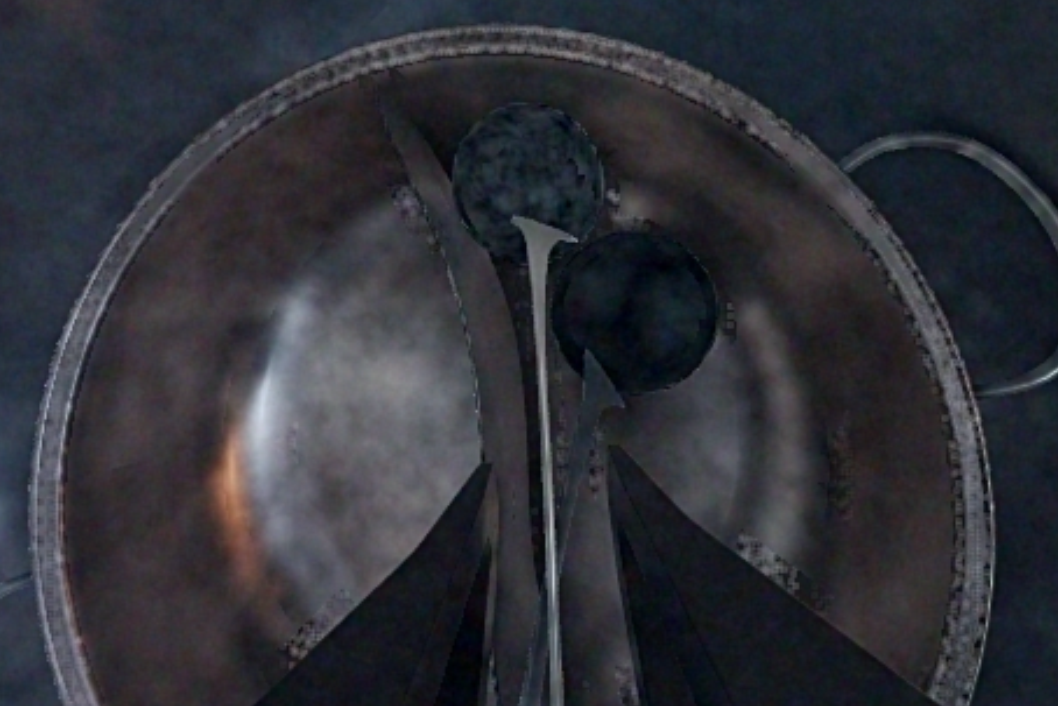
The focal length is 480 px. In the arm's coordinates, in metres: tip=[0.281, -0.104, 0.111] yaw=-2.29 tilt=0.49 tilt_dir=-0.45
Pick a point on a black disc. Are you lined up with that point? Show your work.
Black disc: at (658, 336)
Spot straight below the gripper: (583, 396)
Offset right in the image ≈ 0.034 m
Offset up in the image ≈ 0.026 m
Image right, in the arm's axes = (cos(yaw), sin(yaw)) = (cos(-2.29), sin(-2.29)) = (-0.659, -0.752)
Image up, in the arm's axes = (-sin(yaw), cos(yaw)) = (0.752, -0.659)
Move = offset right × image right + offset up × image up = 0.034 × (-0.659, -0.752) + 0.026 × (0.752, -0.659) = (-0.003, -0.043) m
Goal = tip + move = (0.281, -0.104) + (-0.003, -0.043) = (0.278, -0.147) m
Distance to move = √((-0.003)² + (-0.043)²) = 0.043 m
Lined up (within 0.02 m)? 0.043 ≥ 0.02, so no
